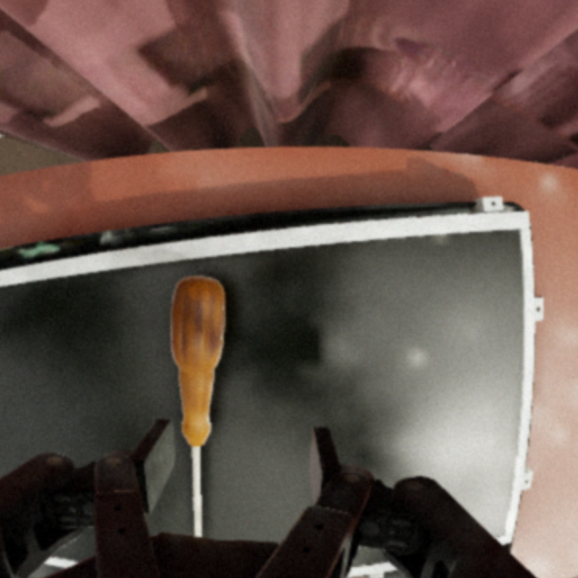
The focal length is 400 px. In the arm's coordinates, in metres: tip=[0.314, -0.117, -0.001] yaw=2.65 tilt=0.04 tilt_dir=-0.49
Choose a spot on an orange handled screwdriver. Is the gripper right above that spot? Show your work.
Orange handled screwdriver: pixel (188, 334)
Going straight down, the gripper lands at: (258, 383)
Offset right in the image ≈ -0.035 m
Offset up in the image ≈ 0.033 m
Image right, in the arm's axes = (cos(yaw), sin(yaw)) = (cos(2.65), sin(2.65)) = (-0.882, 0.472)
Image up, in the arm's axes = (-sin(yaw), cos(yaw)) = (-0.472, -0.882)
Move = offset right × image right + offset up × image up = -0.035 × (-0.882, 0.472) + 0.033 × (-0.472, -0.882) = (0.015, -0.046) m
Goal = tip + move = (0.314, -0.117) + (0.015, -0.046) = (0.329, -0.163) m
Length of the move = √(0.015² + (-0.046)²) = 0.048 m
Lined up (within 0.02 m)? 0.048 ≥ 0.02, so no
